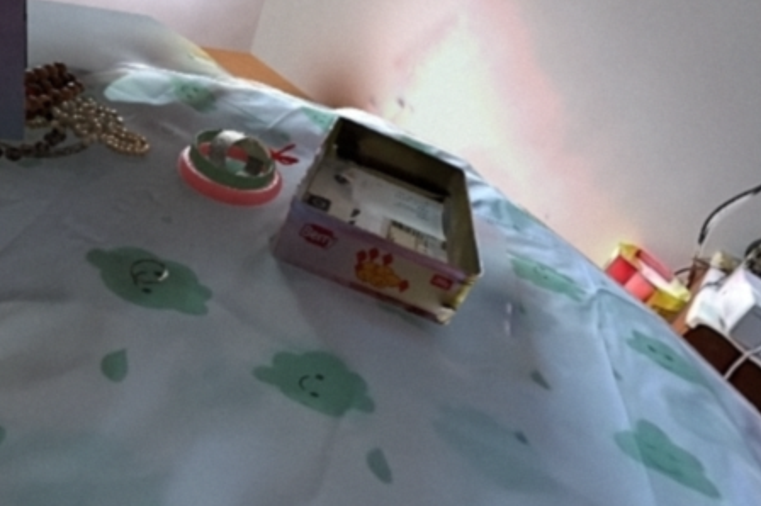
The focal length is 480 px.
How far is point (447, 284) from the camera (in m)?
0.344
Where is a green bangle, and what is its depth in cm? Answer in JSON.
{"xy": [218, 174], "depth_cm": 36.3}
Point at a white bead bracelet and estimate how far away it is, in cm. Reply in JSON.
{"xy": [73, 114], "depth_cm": 33.9}
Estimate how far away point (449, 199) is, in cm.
51.6
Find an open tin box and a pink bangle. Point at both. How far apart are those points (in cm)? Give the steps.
Open tin box: at (349, 258), depth ≈ 34.3 cm
Pink bangle: at (248, 197), depth ≈ 37.0 cm
Difference across the image ≈ 9.0 cm
Depth difference = 37.0 − 34.3 = 2.7 cm
Total distance = √(difference across the image² + depth difference²) = √(9.0² + 2.7²) = 9.4 cm
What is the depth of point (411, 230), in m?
0.451
